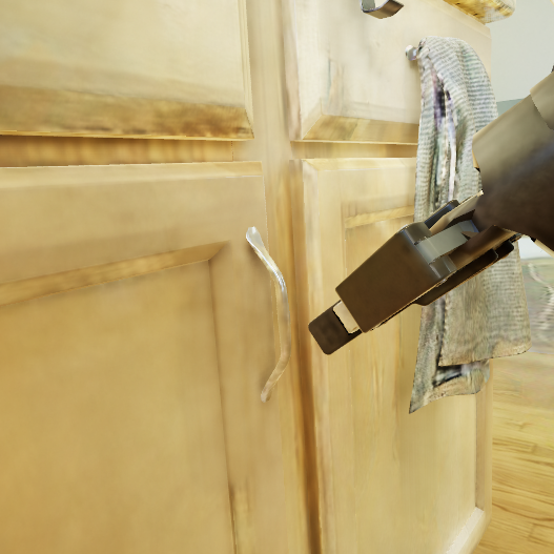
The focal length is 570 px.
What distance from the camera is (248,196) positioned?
360 millimetres

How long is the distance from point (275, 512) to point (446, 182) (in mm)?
339

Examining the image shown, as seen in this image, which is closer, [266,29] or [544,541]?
[266,29]

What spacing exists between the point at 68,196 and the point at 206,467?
0.192m

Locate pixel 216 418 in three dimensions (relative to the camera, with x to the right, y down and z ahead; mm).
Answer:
(-39, 91, 359)

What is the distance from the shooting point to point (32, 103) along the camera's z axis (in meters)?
0.246

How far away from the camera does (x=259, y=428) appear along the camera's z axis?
0.381 meters

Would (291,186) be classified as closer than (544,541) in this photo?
Yes

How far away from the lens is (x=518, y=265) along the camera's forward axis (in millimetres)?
595

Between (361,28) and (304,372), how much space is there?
285 mm

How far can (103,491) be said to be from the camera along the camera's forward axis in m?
0.289

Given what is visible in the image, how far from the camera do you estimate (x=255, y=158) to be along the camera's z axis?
401mm

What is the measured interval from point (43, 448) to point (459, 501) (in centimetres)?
68.0

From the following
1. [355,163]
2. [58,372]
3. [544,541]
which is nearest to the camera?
[58,372]

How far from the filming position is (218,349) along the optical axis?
35.6cm

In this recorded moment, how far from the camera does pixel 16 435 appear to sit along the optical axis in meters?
0.249

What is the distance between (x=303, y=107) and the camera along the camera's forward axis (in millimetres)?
421

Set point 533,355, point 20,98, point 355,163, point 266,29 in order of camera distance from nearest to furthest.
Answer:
point 20,98, point 266,29, point 355,163, point 533,355

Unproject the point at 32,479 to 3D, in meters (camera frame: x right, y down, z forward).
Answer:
(-0.113, 0.094, 0.256)

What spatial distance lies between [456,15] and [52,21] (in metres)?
0.546

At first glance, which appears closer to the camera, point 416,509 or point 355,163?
point 355,163

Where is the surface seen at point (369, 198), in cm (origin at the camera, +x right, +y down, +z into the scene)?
(8.0, -6.8, 49.7)

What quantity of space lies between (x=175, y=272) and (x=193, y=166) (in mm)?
62
